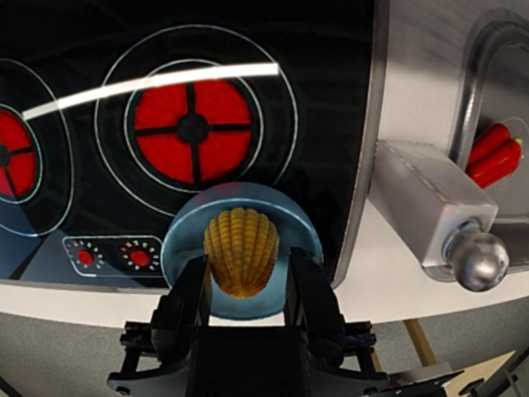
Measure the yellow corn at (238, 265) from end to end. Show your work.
True size ≈ 4.3 cm
Edges: (236, 297), (244, 210)
Size in pixels = √((244 − 236)² + (297 − 210)²) = 87 px
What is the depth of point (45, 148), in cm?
12.8
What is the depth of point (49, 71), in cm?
10.5
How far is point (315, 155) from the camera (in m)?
0.14
